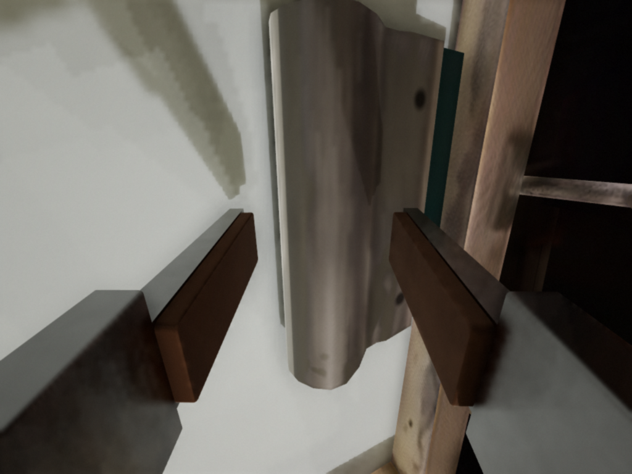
(1) Which has the larger depth value, pixel (402, 286) or pixel (366, 326)?
Solution: pixel (366, 326)
(2) Check if pixel (249, 422) is closer to camera than the grey metal squeegee seen at (336, 115). Return a boolean.
Solution: false
(3) Please report the distance between the lens and pixel (168, 49). Give it in inches.
Solution: 3.1 inches
(4) Measure how far the grey metal squeegee seen at (336, 115) and pixel (116, 143) are from each other. Give it in inches.
Solution: 2.3 inches
(5) Where along the depth axis is pixel (43, 221), counting from the camera, in inches?
Solution: 3.0 inches
(6) What distance is there between pixel (85, 116) and pixel (366, 326), in inches?
Solution: 4.3 inches
(7) is pixel (85, 116) closer than 6.3 inches to the camera
Return a boolean.
Solution: true
(8) Pixel (43, 221) is how far from pixel (402, 286), in inches?
Solution: 3.7 inches
